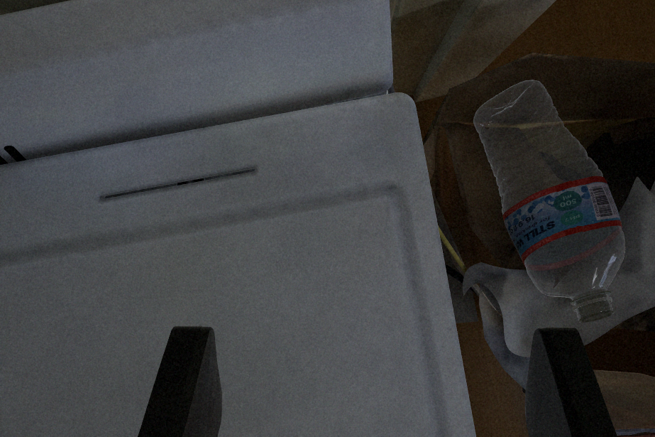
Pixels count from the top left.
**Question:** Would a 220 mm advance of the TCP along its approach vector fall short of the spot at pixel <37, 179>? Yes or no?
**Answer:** yes

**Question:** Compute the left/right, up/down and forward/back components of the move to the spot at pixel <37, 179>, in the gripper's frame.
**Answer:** left 191 mm, down 125 mm, forward 290 mm

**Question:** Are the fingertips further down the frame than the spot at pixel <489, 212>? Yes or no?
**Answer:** yes

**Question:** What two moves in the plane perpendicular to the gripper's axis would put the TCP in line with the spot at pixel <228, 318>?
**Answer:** left 81 mm, down 195 mm

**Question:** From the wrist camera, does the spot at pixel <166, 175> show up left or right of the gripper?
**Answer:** left

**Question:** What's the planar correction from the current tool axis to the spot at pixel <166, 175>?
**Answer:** left 117 mm, down 123 mm

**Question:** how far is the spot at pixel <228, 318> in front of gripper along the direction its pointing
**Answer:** 248 mm

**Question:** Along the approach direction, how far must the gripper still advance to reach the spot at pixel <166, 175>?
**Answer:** 292 mm

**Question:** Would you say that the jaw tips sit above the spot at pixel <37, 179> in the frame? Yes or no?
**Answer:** no

